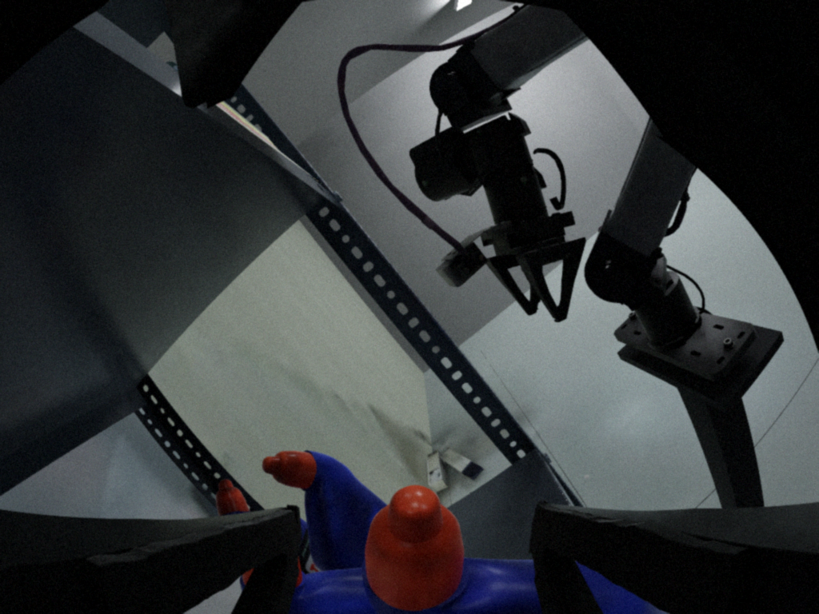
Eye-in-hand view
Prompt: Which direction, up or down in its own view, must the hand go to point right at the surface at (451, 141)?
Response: up

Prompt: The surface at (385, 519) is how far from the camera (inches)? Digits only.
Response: 3.8

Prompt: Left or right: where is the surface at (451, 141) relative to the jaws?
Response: right

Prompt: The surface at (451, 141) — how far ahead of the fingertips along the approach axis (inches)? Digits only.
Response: 11.1

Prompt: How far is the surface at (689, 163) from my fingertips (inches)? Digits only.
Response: 12.8

